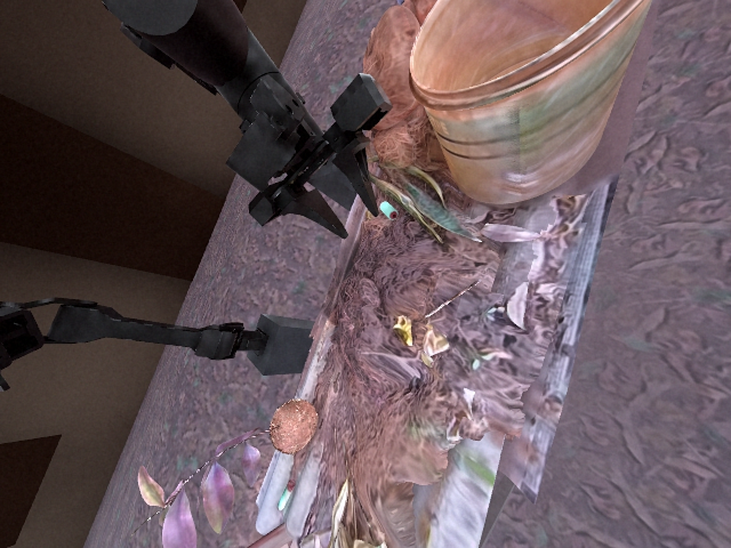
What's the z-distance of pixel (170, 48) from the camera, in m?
Maybe 0.126 meters.
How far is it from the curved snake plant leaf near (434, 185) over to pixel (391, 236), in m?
I'd say 0.111 meters.
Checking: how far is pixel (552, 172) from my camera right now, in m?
Maybe 0.251 meters.
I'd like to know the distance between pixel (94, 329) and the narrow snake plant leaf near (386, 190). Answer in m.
Somewhere around 0.661 meters.
